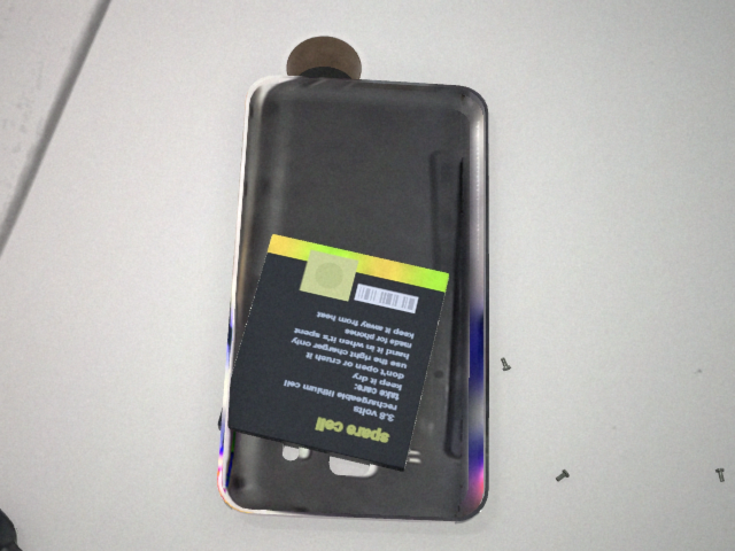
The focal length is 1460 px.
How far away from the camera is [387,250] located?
420 millimetres

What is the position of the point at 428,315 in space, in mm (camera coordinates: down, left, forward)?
(11, -17, 408)

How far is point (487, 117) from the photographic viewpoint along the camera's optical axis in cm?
43.3

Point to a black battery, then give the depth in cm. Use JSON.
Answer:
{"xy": [291, 382], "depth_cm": 39.8}

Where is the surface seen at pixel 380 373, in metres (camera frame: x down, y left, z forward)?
(0.027, -0.004, 0.400)

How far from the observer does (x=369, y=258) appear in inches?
16.31

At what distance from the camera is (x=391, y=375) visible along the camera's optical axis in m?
0.40

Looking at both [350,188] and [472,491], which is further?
[350,188]

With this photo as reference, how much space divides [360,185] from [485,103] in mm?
45

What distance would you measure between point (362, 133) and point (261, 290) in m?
0.06

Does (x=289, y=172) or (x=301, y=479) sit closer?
(x=301, y=479)

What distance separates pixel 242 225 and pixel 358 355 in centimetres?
5.2

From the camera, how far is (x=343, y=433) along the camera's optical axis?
393mm

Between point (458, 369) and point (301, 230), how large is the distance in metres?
0.06

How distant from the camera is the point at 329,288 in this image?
410 millimetres

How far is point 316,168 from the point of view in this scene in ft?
1.41

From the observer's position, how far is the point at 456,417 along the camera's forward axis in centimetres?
40.0
